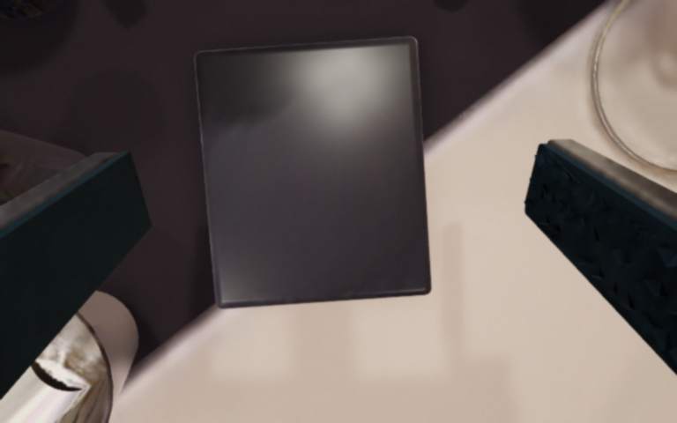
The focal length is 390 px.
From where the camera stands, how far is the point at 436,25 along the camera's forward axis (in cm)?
16.5

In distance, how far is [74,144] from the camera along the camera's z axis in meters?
0.167

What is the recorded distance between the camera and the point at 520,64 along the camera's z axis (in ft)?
0.544

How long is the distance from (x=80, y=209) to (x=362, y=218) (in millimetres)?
97

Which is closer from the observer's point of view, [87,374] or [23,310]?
[23,310]

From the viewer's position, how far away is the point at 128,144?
167mm

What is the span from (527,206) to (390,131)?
6.8 cm

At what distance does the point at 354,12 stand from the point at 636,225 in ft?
0.464

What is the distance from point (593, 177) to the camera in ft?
0.232

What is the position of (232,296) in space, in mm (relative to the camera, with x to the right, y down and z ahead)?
(-42, 34, 152)

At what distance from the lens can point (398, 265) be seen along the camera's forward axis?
0.152 m

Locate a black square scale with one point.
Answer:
[278, 137]

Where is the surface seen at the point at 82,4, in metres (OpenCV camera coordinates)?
(-0.109, -0.088, 0.164)

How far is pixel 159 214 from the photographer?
0.169m

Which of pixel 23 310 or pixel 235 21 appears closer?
pixel 23 310

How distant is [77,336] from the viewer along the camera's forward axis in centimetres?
15.8

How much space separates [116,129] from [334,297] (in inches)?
4.65

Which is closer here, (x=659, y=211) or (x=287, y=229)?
(x=659, y=211)
